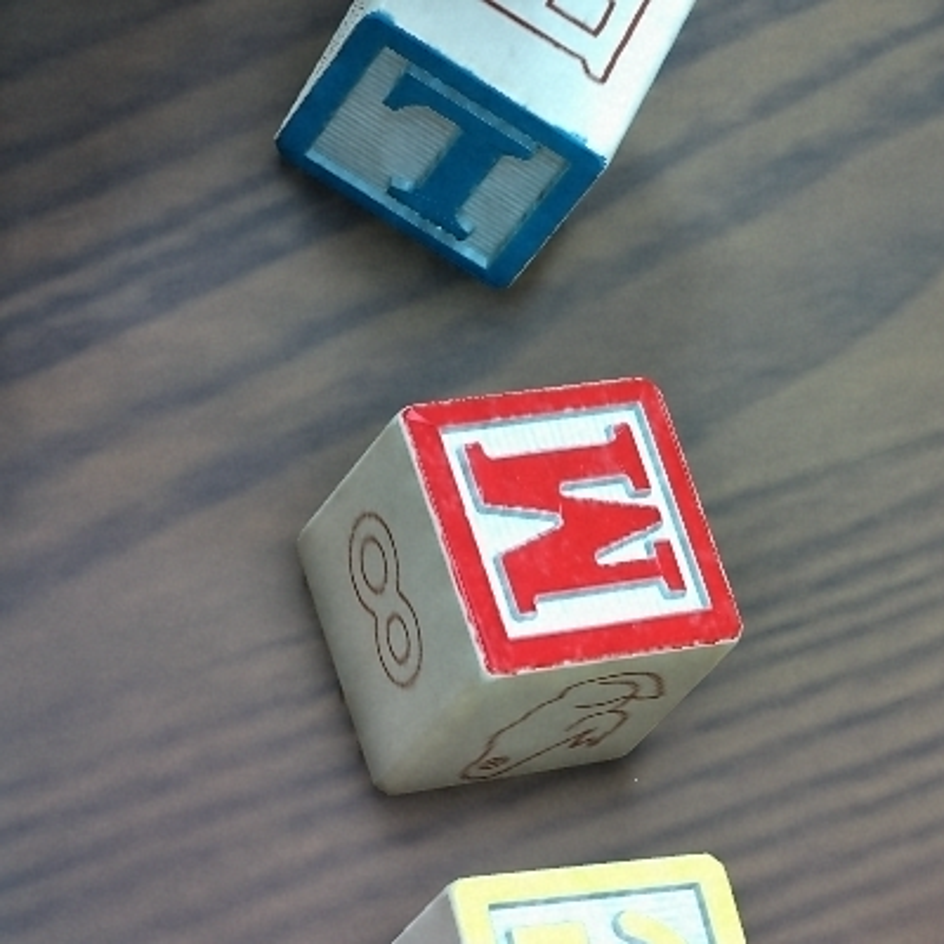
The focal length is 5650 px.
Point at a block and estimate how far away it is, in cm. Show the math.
Position in the image: (520, 579)
Endpoints: (328, 642), (705, 519)
Size in pixels = √((705 − 328)² + (642 − 519)²) = 397 px
Actual size ≈ 4.1 cm
Distance = focal length × actual size / size in pixels = 5650 × 4.1 / 397 = 58.4 cm
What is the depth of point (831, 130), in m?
0.64
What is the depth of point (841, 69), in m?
0.64
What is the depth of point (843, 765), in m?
0.60
